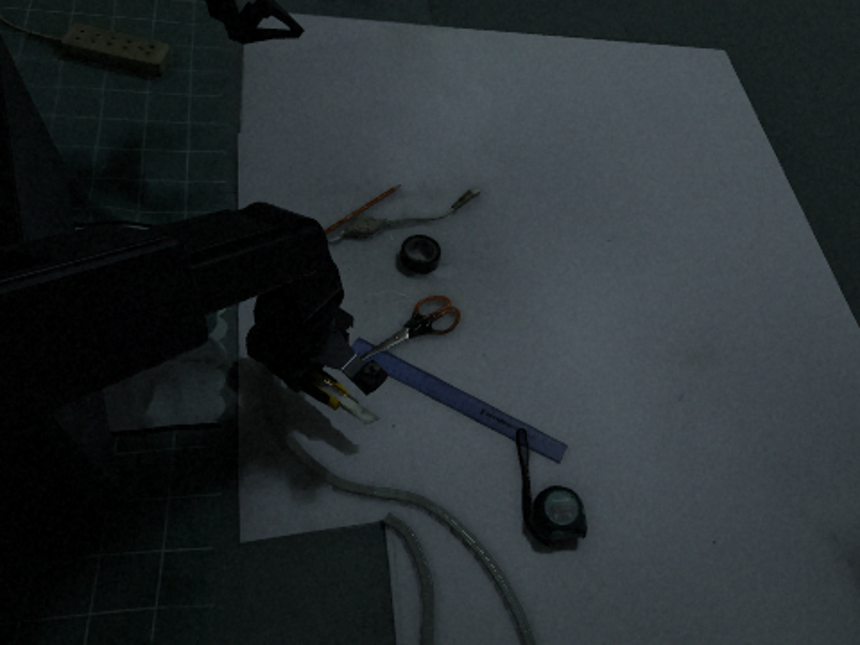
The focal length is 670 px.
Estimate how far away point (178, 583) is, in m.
0.710
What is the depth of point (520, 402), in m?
0.903
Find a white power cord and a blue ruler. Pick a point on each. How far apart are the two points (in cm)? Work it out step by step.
White power cord: pixel (364, 224), depth ≈ 97.0 cm
Blue ruler: pixel (421, 382), depth ≈ 88.3 cm
Difference in the image plane ≈ 24.5 cm
Depth difference = 97.0 - 88.3 = 8.7 cm
Straight-line distance = √(difference in the image plane² + depth difference²) = √(24.5² + 8.7²) = 26.0 cm
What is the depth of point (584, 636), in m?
0.771
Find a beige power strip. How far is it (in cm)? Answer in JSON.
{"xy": [153, 61], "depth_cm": 102.9}
